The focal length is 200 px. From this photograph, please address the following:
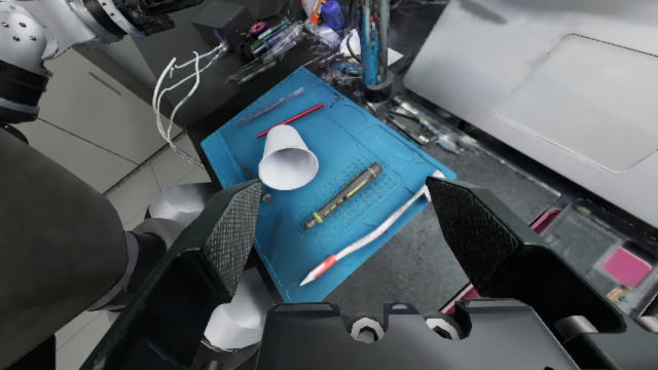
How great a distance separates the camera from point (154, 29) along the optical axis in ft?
0.889

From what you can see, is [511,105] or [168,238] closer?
[511,105]

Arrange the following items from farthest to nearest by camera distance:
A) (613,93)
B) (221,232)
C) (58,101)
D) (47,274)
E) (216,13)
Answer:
(58,101)
(216,13)
(613,93)
(47,274)
(221,232)

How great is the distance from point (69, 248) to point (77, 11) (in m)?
0.288

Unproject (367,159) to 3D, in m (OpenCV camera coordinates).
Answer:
(0.050, -0.032, 0.263)

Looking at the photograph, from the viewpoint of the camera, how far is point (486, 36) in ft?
0.704

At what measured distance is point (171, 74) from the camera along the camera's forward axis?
51.2cm

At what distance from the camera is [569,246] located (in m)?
0.181

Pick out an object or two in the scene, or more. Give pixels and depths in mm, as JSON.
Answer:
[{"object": "upright pole", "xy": [381, 91], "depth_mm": 282}, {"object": "yellow black screwdriver", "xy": [356, 184], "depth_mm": 235}, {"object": "plastic cup", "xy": [288, 163], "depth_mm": 287}, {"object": "toothbrush", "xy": [376, 230], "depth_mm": 212}]

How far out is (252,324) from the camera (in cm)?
25.4

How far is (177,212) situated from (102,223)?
0.169 m

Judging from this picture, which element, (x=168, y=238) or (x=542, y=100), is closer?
(x=542, y=100)

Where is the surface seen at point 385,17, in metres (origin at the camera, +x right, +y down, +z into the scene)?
(0.058, -0.174, 0.212)

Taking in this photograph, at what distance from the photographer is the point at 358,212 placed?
0.238 metres

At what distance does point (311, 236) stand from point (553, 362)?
0.228 meters

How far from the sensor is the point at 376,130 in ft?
0.914

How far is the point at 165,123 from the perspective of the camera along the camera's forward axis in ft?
4.653

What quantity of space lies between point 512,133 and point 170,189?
51.2 centimetres
